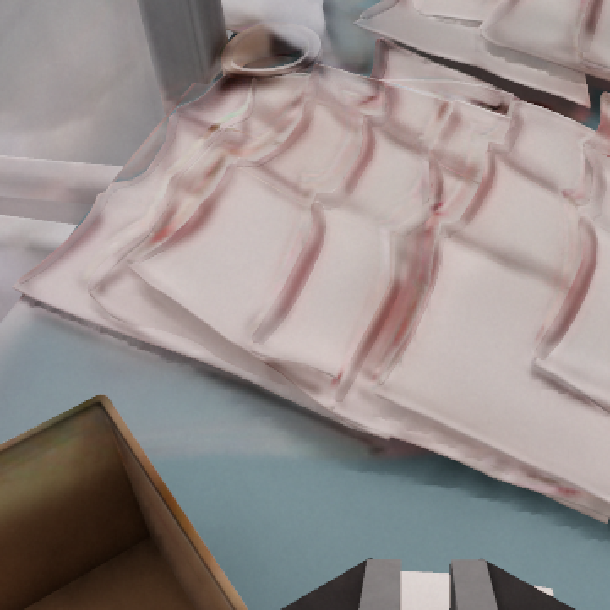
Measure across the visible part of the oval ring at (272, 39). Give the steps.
Actual size ≈ 7.9 cm
Edges: (221, 55), (320, 46)
Size in the image = sqrt((320 - 221)^2 + (55 - 46)^2) = 99 px
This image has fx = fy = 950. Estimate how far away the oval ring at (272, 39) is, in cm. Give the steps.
Depth = focal length * actual size / size in the image = 950 * 7.9 / 99 = 75.8 cm
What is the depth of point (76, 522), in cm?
43.8
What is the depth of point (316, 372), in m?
0.513
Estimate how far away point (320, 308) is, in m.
0.527
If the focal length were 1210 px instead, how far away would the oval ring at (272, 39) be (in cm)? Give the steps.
Depth = focal length * actual size / size in the image = 1210 * 7.9 / 99 = 96.6 cm
